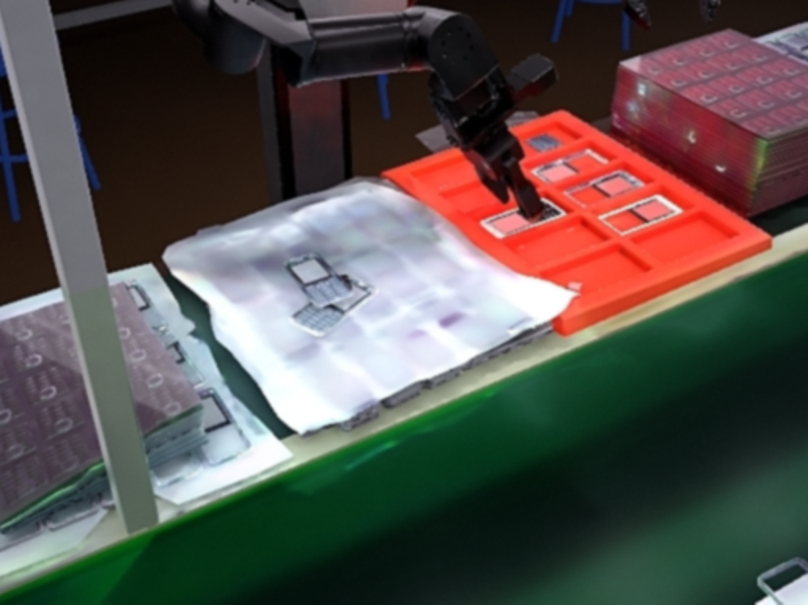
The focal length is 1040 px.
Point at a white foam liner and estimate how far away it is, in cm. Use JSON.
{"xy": [385, 338], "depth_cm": 134.3}
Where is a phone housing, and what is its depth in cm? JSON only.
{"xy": [315, 266], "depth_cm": 147.2}
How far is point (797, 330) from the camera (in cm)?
137.7
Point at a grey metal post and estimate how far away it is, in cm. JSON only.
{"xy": [85, 307], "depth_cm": 95.5}
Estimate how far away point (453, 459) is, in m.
1.212
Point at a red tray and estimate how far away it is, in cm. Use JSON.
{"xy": [637, 266], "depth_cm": 148.2}
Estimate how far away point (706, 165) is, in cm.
163.2
